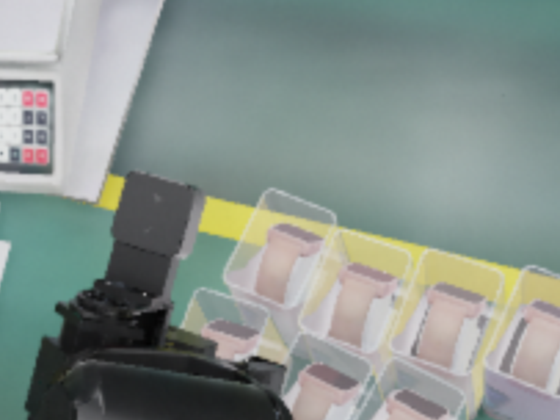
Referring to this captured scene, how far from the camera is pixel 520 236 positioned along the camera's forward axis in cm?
127.3

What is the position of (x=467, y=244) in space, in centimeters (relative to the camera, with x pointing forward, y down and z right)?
(127.6, 2.8, 15.8)

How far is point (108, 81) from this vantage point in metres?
1.350

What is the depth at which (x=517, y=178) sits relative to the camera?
1.292 metres

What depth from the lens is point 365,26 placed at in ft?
4.482

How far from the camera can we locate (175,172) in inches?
52.60

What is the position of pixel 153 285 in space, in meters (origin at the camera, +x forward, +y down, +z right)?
(0.880, 0.046, -0.077)

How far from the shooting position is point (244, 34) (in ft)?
4.528

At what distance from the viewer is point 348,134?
1.328m

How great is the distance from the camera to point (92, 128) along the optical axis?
133.4cm

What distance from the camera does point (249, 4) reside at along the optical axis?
1392 mm
